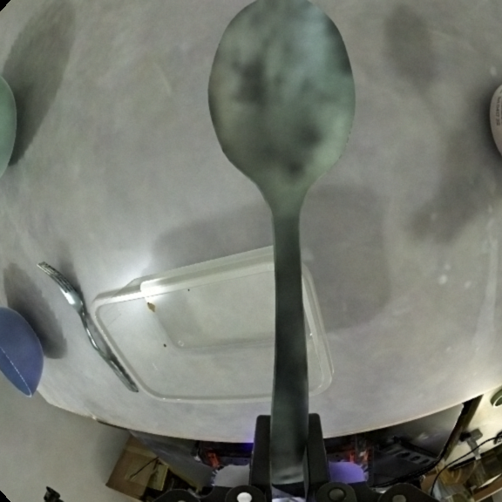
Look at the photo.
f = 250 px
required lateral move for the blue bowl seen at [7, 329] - left
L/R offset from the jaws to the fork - 217 millimetres to the left
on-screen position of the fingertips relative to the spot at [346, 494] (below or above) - above
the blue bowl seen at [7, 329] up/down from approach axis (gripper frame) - 34 millimetres down
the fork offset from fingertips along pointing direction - 110 millimetres
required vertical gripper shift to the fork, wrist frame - 4 millimetres up
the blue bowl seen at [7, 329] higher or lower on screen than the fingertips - higher
